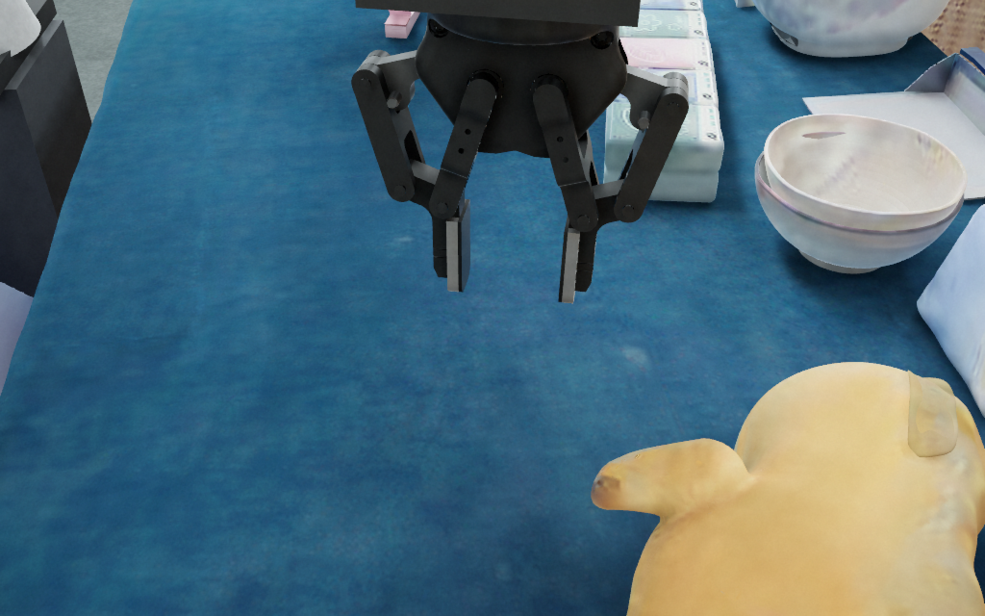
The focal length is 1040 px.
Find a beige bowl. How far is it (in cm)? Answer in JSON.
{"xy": [859, 185], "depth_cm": 66.3}
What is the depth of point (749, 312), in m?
0.603
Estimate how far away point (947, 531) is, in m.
0.384
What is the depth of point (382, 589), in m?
0.453
